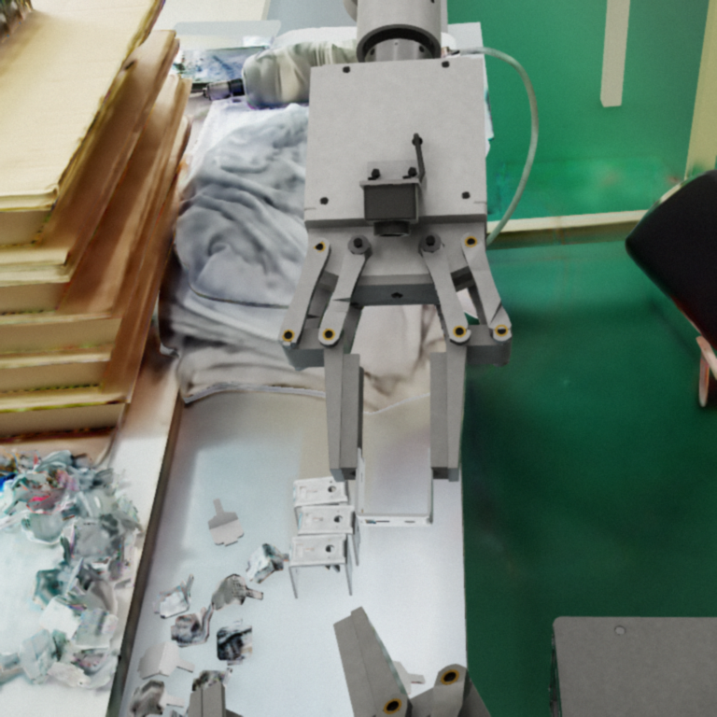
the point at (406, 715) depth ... 291 mm.
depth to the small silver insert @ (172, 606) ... 588 mm.
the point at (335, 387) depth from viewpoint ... 459 mm.
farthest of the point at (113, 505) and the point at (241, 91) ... The point at (241, 91).
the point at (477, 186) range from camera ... 481 mm.
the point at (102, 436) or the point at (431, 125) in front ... The point at (431, 125).
